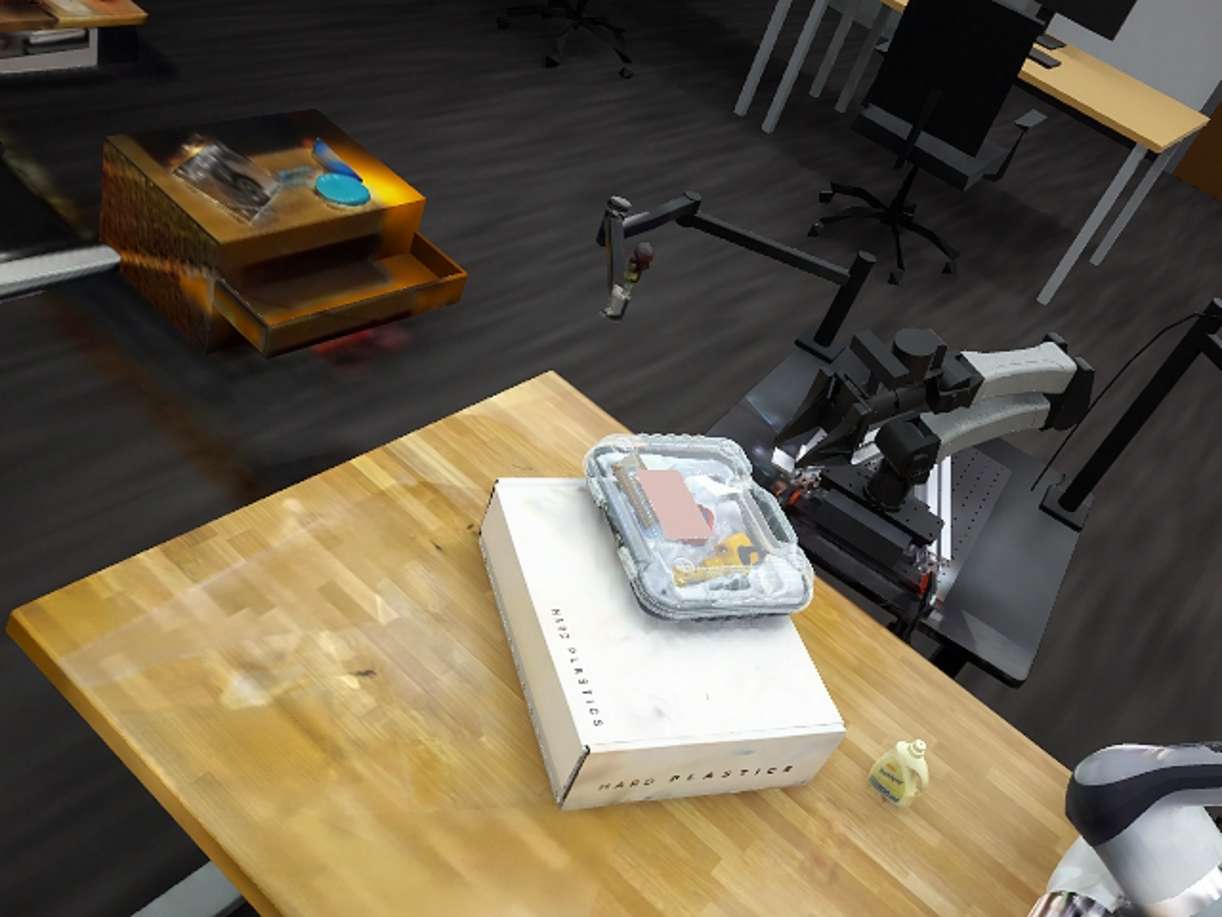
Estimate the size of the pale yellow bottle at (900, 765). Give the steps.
True size ~ 6.1 cm
Opposite edges: (887, 752), (924, 790)
Size in the image = sqrt((924 - 887)**2 + (790 - 752)**2) = 53 px
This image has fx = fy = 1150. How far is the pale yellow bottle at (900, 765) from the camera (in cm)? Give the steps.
Depth = focal length * true size / size in the image = 1150 * 6.1 / 53 = 132.4 cm
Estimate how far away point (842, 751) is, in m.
1.457
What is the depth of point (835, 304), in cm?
212.3
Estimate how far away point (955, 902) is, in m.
1.335
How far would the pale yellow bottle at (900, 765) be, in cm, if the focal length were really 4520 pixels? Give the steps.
Depth = focal length * true size / size in the image = 4520 * 6.1 / 53 = 520.2 cm
